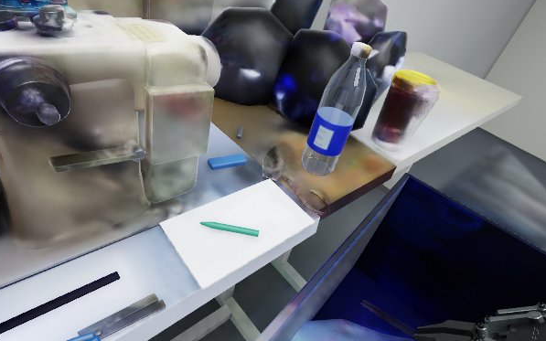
1. Judging by depth only, is the sewing machine dial seen at [24, 86] nearer to the viewer than the brown jar seen at [401, 118]?
yes
2. In this photo, does the white rectangular block seen at [273, 225] lie less than 8.3 inches from the point the shot was taken from?
no
3. Which has the larger depth value, the clear water bottle seen at [337, 129] or the sewing machine lever seen at [127, 152]?
clear water bottle
